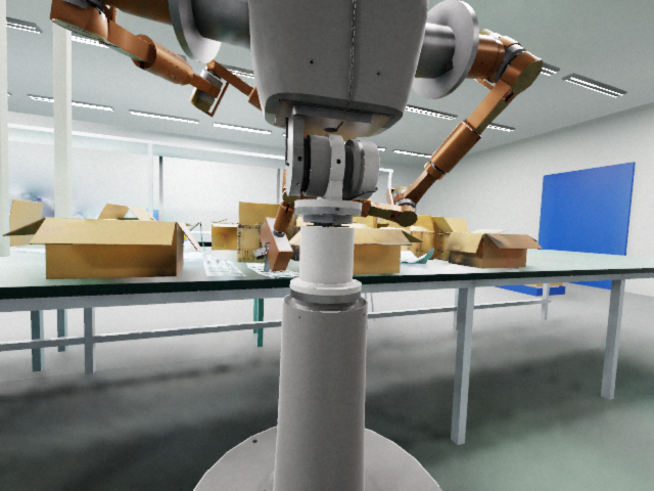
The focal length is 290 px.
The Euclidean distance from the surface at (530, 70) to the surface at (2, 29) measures 1768 millimeters.
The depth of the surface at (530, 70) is 618 millimeters.
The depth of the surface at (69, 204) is 1166 millimeters.
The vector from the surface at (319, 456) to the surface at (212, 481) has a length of 320 millimeters.
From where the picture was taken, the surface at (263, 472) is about 650 millimeters away.
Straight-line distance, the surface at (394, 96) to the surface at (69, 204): 1352 millimeters.
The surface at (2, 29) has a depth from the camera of 1073 millimeters.
